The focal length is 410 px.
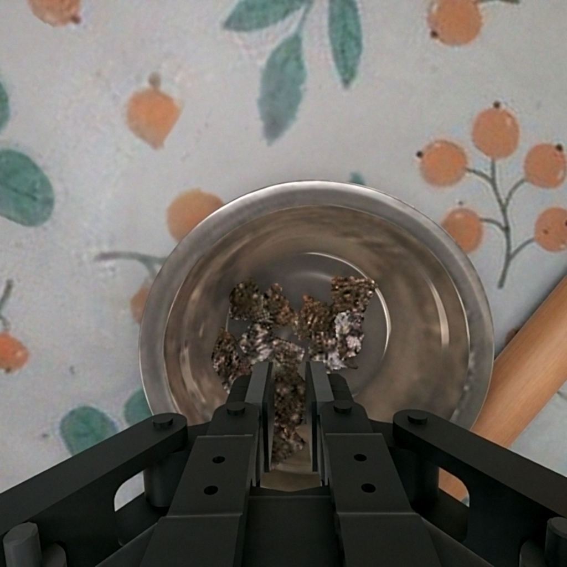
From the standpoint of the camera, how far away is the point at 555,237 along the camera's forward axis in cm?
19.2

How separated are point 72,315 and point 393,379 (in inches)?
6.17

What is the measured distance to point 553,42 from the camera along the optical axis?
17.8cm

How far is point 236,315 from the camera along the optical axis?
7.47 inches

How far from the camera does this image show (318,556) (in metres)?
0.064

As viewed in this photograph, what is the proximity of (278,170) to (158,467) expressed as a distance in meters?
0.133

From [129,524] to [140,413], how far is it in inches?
4.60

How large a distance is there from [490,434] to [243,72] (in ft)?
0.636

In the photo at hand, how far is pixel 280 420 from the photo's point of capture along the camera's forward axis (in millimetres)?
155

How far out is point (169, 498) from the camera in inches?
3.99

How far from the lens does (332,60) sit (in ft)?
0.585

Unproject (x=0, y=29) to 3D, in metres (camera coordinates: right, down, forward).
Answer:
(-0.121, -0.109, 0.175)

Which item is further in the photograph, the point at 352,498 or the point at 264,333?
the point at 264,333

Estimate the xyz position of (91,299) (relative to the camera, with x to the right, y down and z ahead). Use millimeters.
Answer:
(-93, 8, 197)

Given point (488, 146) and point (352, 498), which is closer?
point (352, 498)

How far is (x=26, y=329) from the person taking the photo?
0.656 ft

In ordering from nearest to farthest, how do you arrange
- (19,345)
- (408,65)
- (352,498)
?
(352,498) → (408,65) → (19,345)
